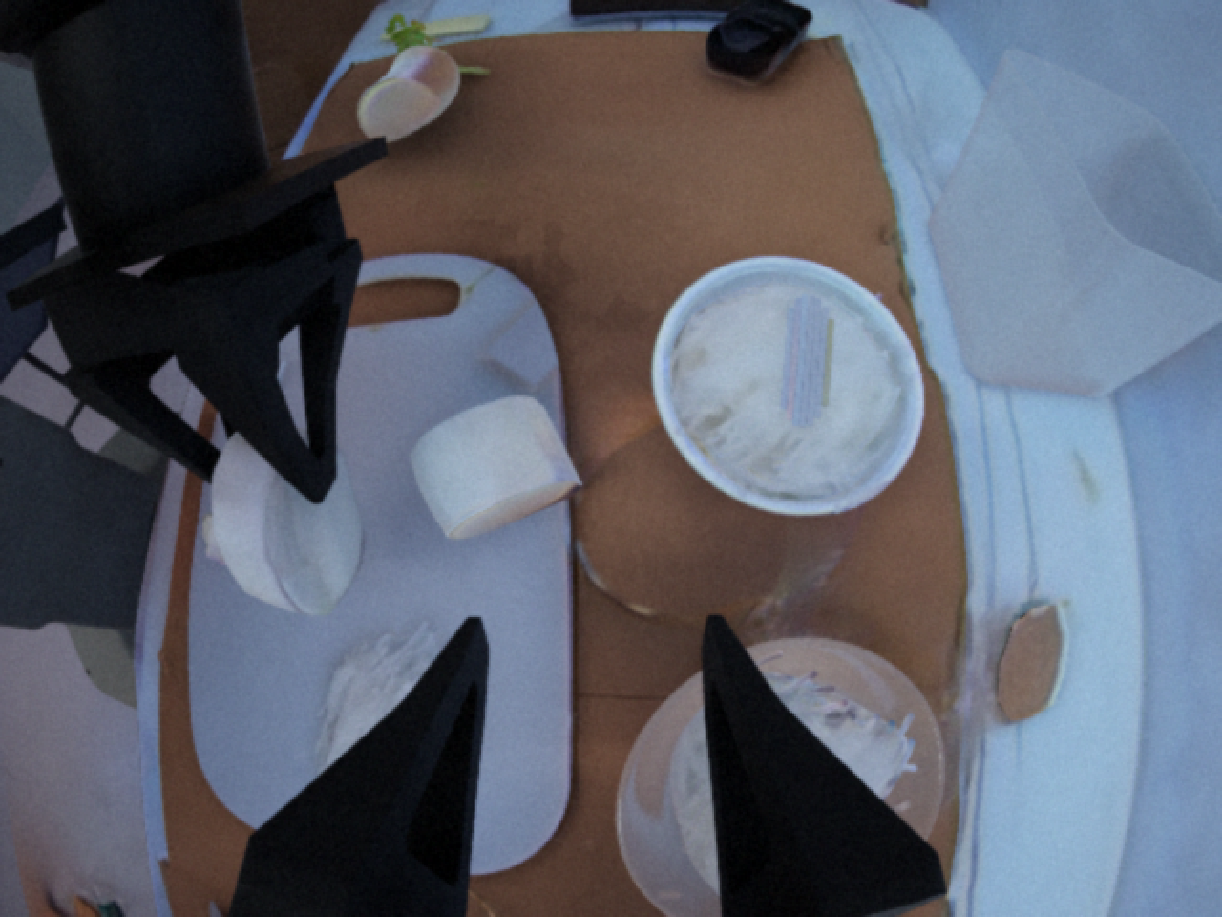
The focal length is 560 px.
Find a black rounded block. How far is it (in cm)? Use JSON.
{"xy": [739, 41], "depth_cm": 31.3}
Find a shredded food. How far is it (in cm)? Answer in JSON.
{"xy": [842, 447], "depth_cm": 20.3}
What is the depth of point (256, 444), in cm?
12.8
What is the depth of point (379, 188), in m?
0.32
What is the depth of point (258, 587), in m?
0.15
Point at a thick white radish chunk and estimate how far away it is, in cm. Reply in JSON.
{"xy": [254, 503], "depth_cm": 13.6}
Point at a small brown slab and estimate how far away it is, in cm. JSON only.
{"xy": [1035, 684], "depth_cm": 20.4}
